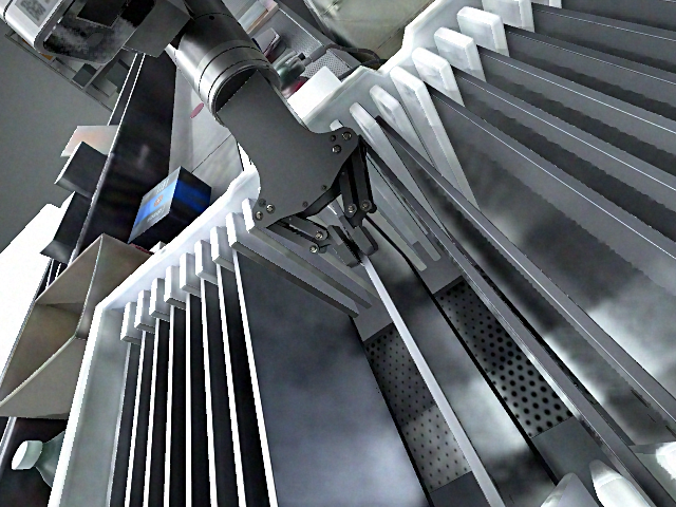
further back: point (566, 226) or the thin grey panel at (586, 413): Point (566, 226).
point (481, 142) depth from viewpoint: 8.9 inches.
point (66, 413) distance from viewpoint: 20.0 inches.
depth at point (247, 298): 11.1 inches.
